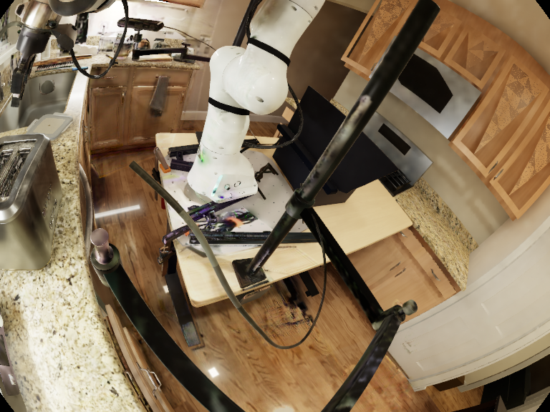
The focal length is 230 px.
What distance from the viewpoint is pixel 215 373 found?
1024 mm

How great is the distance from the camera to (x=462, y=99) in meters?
1.007

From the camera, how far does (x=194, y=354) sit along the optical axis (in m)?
1.055

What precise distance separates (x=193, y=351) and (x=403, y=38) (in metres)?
1.484

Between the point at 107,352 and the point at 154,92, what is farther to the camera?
the point at 154,92

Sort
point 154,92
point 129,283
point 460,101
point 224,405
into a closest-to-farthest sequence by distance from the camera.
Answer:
point 224,405 → point 129,283 → point 460,101 → point 154,92

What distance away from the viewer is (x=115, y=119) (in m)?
1.491

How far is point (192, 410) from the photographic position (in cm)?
81.6

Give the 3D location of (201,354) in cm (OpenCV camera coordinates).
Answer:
(-42.0, 85.0, 107.3)

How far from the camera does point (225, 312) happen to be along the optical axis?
131.9 centimetres

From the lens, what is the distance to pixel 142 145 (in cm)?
194.4

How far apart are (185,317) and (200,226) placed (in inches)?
33.67

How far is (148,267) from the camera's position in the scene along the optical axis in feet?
4.222

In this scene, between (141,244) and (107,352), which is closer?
(107,352)

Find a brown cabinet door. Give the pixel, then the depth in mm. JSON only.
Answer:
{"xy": [172, 111], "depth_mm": 1799}

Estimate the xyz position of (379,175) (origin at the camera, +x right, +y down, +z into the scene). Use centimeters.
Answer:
(29.4, -8.5, 59.2)

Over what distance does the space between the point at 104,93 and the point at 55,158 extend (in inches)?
47.02

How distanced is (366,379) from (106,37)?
2.299 meters
